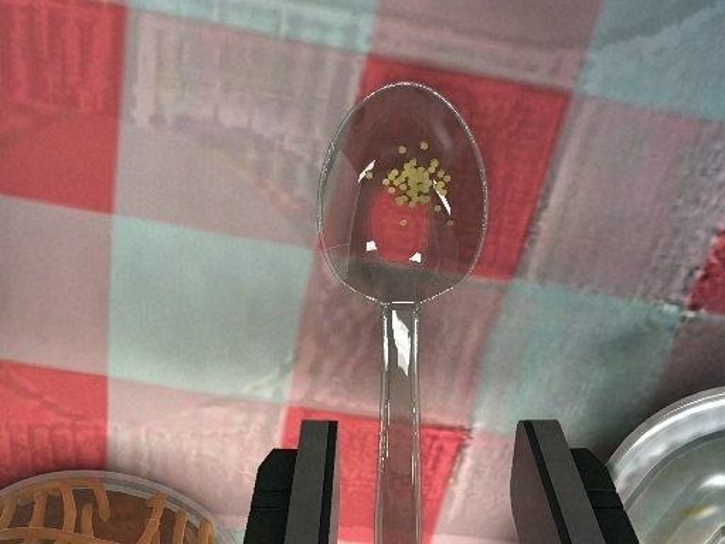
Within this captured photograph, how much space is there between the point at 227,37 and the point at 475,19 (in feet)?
0.146

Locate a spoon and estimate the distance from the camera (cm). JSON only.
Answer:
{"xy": [432, 128], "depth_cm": 14.3}

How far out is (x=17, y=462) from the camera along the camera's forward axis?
0.612ft

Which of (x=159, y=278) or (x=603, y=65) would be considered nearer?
(x=603, y=65)

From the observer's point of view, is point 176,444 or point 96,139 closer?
point 96,139

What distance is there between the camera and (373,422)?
0.596 ft

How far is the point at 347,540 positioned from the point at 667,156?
0.121 meters

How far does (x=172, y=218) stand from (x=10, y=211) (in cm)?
3.2

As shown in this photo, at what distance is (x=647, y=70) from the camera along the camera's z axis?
0.143 metres

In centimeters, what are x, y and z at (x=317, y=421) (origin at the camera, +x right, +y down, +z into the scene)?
(-0.8, 2.7, 14.2)

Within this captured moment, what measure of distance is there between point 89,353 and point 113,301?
0.015 metres

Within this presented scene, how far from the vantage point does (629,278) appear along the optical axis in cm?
16.4

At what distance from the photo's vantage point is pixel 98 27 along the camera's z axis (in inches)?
5.47

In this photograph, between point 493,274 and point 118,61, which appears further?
point 493,274

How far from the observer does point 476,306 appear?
167 mm

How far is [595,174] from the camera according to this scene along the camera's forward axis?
15.3 cm

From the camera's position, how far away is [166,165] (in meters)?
0.151

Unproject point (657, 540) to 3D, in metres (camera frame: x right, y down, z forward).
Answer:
(0.075, 0.068, 0.198)
